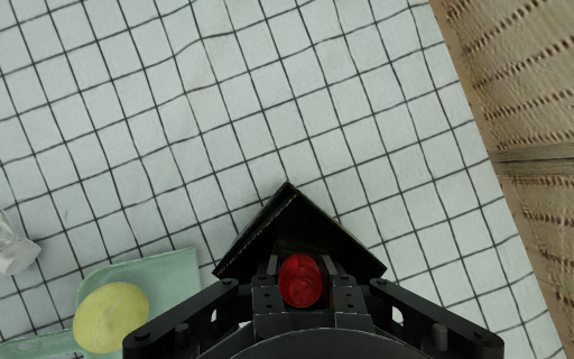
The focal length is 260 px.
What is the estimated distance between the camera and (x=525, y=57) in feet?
1.243

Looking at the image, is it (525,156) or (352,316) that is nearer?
(352,316)

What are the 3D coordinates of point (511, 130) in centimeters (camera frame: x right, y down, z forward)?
(41.5, -9.0, 47.9)

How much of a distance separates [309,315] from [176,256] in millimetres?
230

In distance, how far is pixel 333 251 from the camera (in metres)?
0.291

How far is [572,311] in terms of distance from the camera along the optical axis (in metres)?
0.421

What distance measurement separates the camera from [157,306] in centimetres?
29.3

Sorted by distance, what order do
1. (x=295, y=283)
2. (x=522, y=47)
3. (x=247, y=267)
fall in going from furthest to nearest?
(x=522, y=47) > (x=247, y=267) > (x=295, y=283)

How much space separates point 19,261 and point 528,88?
2.317ft

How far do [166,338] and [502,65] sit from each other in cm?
55.7

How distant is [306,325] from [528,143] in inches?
22.68

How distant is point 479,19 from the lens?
1.309 ft

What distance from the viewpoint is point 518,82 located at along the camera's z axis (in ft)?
1.346

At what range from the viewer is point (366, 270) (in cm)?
21.4

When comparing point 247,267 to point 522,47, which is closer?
point 247,267

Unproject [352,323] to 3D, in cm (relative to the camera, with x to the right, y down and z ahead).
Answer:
(2.2, 4.8, 8.6)

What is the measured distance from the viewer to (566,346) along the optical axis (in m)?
0.431
